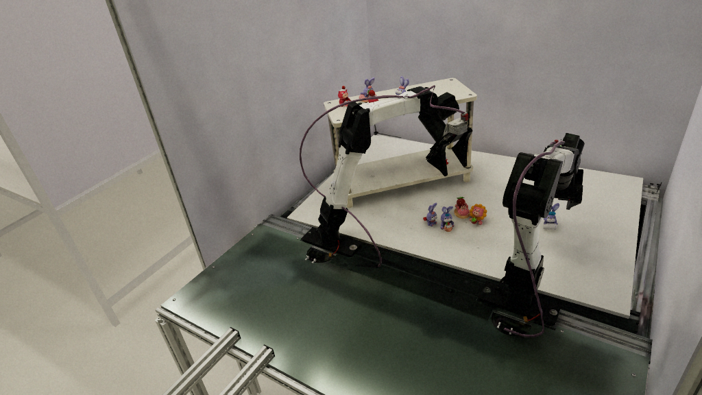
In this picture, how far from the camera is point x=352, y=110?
1.37 m

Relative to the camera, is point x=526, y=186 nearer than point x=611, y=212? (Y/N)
Y

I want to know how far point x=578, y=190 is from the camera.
1.30 m

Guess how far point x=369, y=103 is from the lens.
1.35 m

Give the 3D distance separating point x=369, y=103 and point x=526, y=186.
0.55 m

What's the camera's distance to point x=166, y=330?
1.36 m

